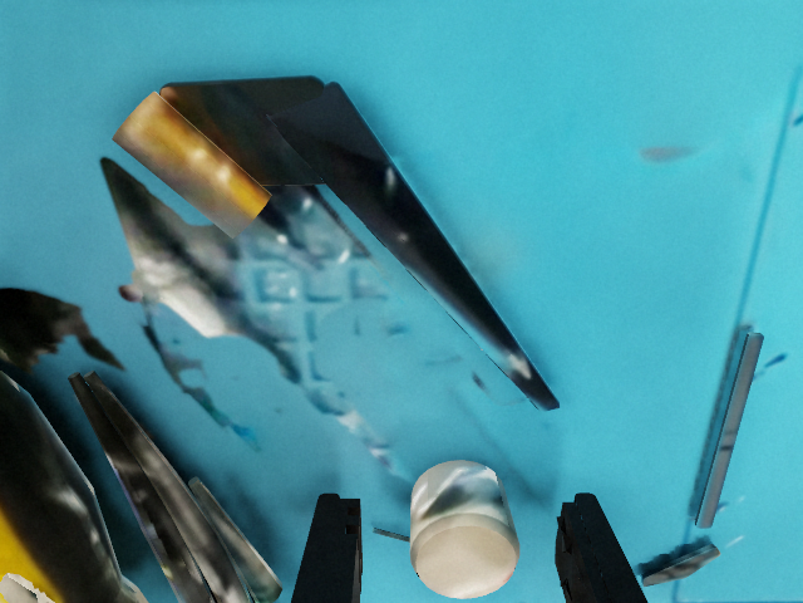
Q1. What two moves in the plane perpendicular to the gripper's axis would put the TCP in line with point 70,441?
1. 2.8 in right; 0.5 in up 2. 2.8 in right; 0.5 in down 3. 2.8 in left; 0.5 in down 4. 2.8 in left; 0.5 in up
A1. 4

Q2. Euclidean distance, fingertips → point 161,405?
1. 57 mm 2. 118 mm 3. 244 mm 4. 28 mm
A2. 1

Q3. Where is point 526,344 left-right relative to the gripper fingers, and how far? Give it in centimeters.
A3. 1.2 cm right.

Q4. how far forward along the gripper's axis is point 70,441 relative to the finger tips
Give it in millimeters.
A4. 10 mm.

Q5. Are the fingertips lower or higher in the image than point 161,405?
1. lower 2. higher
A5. 1

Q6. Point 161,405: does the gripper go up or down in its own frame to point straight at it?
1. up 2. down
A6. 1

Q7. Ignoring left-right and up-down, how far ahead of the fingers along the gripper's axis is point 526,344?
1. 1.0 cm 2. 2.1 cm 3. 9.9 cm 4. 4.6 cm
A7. 1

